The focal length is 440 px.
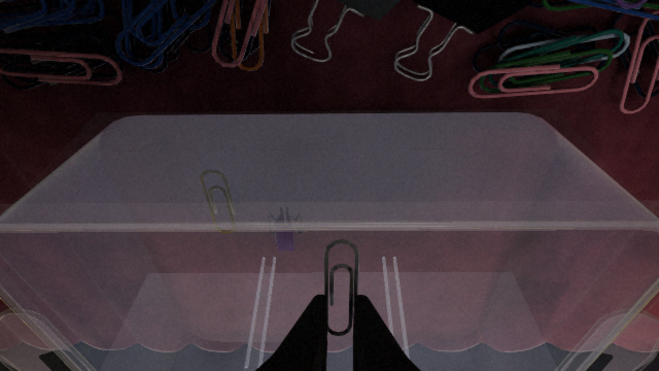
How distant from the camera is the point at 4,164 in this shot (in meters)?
0.142

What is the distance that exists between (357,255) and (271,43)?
57mm

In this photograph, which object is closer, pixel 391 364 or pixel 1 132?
pixel 391 364

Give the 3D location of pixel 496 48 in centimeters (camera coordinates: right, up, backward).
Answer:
(4.2, 3.5, -11.2)

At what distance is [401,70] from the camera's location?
0.116m

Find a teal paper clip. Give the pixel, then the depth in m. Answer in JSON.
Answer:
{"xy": [570, 40], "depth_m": 0.099}

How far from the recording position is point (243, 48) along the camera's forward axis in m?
0.097

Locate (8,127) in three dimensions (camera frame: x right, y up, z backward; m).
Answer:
(-0.093, 0.017, -0.127)

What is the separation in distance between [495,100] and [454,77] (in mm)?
17

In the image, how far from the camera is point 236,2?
0.301ft

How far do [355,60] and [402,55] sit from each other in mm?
12

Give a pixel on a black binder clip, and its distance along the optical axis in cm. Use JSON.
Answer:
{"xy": [488, 15], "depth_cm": 9.7}

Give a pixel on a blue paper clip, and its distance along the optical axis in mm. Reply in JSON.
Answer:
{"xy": [160, 5], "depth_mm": 90}

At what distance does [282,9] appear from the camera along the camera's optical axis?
0.104m

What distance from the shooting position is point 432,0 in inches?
3.85

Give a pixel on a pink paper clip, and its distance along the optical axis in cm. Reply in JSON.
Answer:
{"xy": [630, 73], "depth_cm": 10.9}

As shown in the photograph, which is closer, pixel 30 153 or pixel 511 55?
pixel 511 55

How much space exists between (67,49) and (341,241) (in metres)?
0.076

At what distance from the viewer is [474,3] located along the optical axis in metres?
0.095

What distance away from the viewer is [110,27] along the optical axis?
10.7 centimetres

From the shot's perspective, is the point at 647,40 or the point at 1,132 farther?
the point at 1,132
